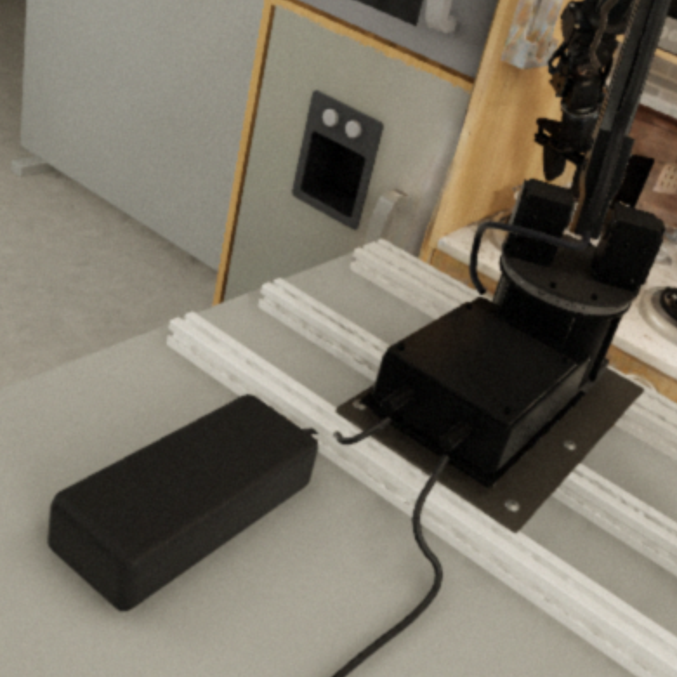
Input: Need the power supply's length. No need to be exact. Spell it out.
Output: Five inches
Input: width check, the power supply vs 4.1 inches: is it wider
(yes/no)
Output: No
